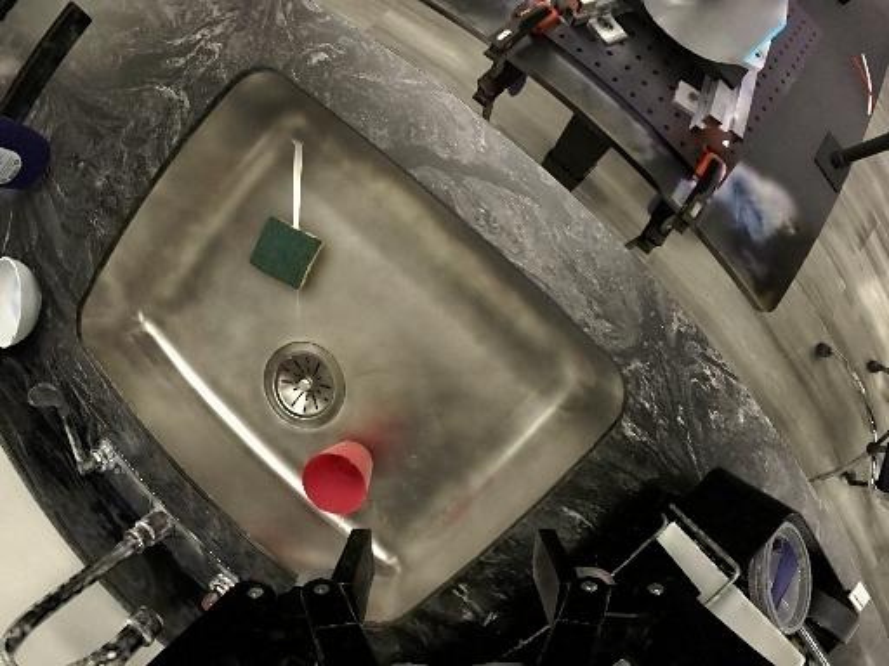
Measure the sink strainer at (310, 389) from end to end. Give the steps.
Real size ≈ 8.2 cm
Endpoints: (284, 364), (328, 407)
Size in pixels = √((328 − 284)² + (407 − 364)²) = 62 px
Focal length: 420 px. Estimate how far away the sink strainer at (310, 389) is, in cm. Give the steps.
Distance = focal length × real size / size in pixels = 420 × 8.2 / 62 = 55.5 cm
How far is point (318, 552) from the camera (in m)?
0.460
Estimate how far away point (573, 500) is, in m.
0.373
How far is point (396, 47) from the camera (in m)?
1.190
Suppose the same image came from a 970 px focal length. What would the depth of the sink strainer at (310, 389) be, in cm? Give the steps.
Distance = focal length × real size / size in pixels = 970 × 8.2 / 62 = 128.3 cm
